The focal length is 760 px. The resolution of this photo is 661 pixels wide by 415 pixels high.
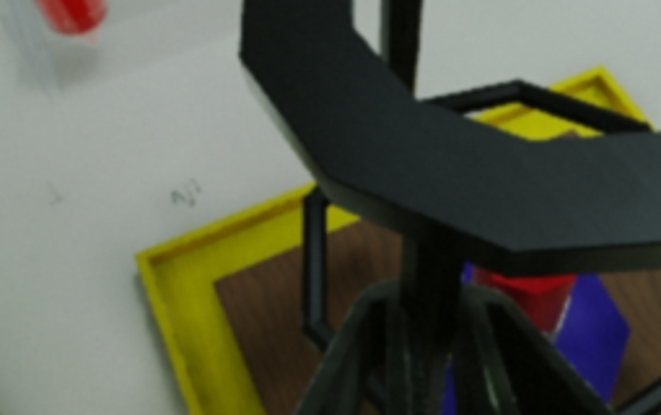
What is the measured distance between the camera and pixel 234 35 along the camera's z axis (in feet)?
1.15

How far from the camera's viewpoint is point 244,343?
0.841 feet

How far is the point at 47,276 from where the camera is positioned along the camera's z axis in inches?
11.44

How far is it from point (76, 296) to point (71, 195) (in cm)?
4.6

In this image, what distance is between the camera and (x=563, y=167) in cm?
9.2

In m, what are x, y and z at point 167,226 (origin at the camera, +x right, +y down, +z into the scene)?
(-0.063, 0.008, 0.297)

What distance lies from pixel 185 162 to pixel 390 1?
0.17 meters

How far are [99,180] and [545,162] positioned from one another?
9.87 inches

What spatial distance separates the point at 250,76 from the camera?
0.351ft

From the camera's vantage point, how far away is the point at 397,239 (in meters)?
0.27

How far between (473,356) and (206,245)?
0.20m

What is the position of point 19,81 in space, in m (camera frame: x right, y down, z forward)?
(-0.136, -0.054, 0.347)

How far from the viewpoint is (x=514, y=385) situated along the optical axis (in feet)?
0.37

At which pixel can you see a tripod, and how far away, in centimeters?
[426,175], 9.3 centimeters

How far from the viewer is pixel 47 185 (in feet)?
1.03
